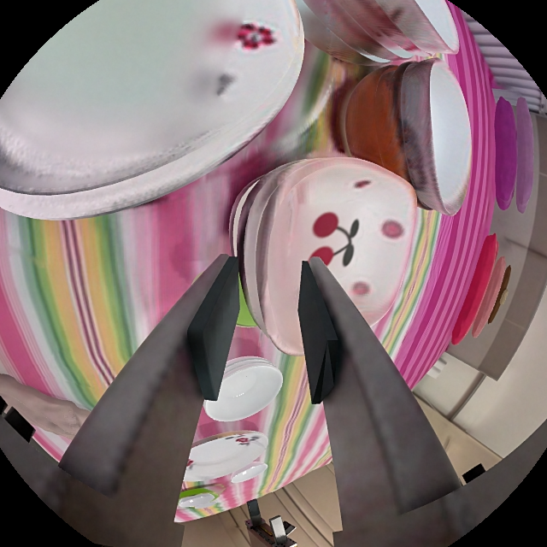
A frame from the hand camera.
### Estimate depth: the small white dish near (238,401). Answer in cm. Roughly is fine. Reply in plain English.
Somewhere near 20 centimetres.

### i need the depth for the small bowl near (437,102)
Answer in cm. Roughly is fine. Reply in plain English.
It's about 13 centimetres away.

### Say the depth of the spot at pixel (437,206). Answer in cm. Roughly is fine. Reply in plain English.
The spot at pixel (437,206) sits about 13 centimetres away.

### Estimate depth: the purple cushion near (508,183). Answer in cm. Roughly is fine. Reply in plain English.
I'd say 62 centimetres.

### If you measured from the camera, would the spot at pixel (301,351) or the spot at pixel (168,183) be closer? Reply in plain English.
That's the spot at pixel (168,183).

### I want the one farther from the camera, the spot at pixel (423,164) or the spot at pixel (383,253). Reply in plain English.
I'd go with the spot at pixel (383,253).

